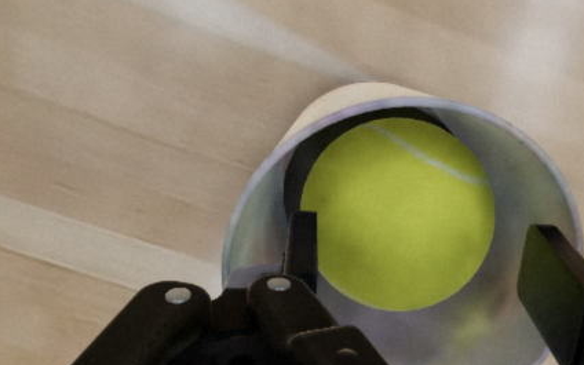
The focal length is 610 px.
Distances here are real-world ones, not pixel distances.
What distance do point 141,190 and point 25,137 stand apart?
0.186ft

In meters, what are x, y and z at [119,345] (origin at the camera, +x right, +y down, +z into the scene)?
(-0.027, 0.026, 0.098)

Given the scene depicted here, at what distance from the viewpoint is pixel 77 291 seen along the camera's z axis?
0.31 meters

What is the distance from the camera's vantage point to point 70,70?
0.27 m

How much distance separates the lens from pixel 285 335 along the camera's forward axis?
101 mm

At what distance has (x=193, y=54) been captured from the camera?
0.27 meters

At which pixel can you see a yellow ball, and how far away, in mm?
[407,255], 172 mm

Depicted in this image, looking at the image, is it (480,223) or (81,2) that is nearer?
(480,223)

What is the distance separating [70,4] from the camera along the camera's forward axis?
10.39 inches

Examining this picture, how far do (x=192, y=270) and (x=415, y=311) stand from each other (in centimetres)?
12.0

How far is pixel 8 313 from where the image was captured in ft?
1.03

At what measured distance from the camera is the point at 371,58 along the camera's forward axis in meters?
0.27

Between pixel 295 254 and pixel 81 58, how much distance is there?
0.18 meters

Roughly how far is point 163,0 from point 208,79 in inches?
1.48

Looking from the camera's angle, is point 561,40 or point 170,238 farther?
point 170,238

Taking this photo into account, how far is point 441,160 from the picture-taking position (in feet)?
0.58

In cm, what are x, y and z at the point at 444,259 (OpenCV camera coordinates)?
(4.4, 2.2, 17.4)
